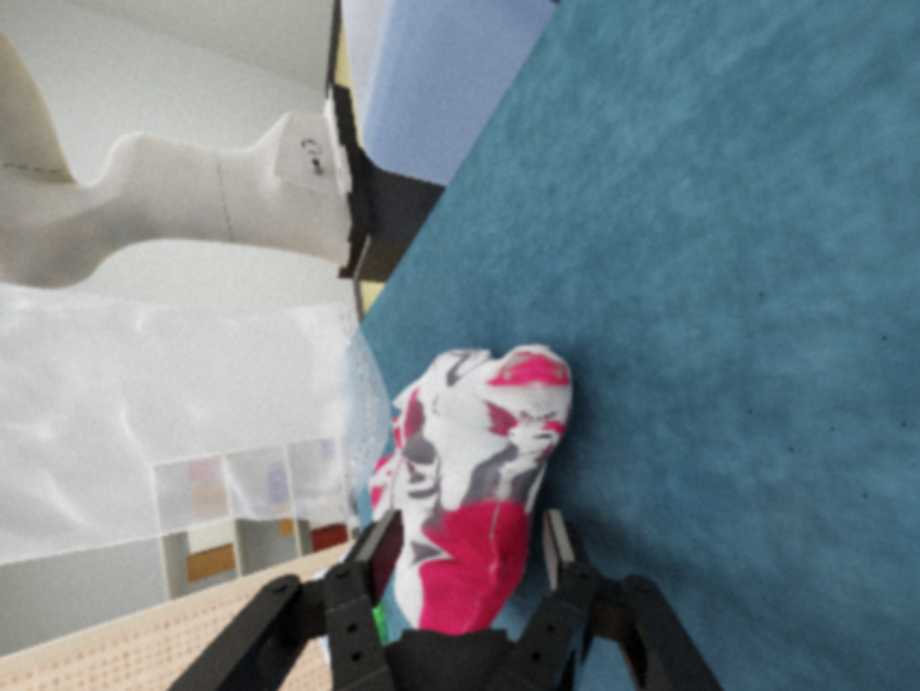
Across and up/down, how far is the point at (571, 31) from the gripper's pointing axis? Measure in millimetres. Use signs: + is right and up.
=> 44, 222
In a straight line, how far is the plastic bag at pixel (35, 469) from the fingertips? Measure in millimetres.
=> 243
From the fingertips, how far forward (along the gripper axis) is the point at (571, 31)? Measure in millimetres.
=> 29
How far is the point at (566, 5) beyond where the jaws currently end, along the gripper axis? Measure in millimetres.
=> 32
